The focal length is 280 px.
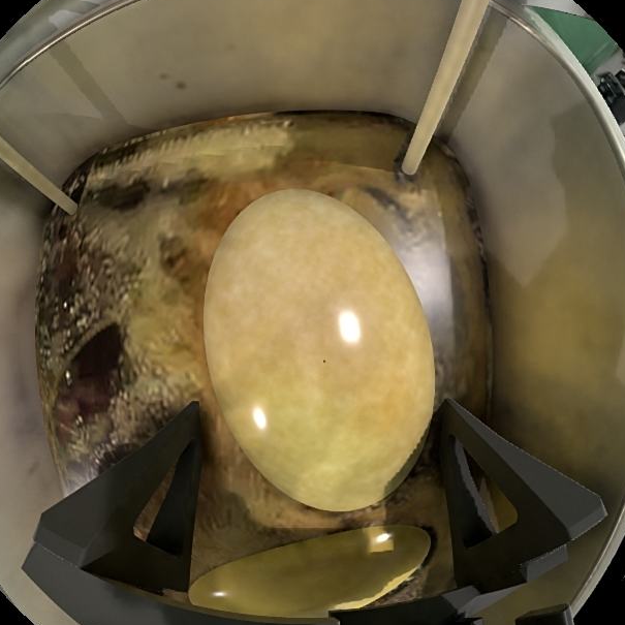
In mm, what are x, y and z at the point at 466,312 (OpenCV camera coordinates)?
(64, 0, 106)

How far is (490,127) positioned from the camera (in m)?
0.084

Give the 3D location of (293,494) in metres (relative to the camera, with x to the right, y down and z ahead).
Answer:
(-0.007, 0.073, 0.098)

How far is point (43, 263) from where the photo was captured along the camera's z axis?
104 millimetres

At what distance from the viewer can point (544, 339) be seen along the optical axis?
0.076 m

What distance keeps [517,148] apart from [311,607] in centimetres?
21.8

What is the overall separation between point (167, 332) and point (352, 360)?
2.85 inches

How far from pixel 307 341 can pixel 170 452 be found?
5.8 cm

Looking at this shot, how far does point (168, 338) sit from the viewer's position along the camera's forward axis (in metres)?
0.103

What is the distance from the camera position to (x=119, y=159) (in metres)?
0.108

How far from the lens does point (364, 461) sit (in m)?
0.092

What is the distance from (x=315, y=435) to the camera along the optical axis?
0.296 feet

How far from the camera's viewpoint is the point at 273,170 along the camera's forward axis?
108mm

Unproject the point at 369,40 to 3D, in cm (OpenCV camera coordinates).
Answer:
(2.2, -10.3, 7.1)

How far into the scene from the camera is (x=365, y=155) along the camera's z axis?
0.109 meters

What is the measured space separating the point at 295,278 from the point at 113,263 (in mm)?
85

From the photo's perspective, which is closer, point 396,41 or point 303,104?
point 396,41

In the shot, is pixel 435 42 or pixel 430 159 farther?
pixel 430 159

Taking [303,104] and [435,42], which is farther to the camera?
[303,104]

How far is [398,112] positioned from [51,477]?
0.879 feet

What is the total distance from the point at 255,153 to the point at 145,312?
8.2 cm
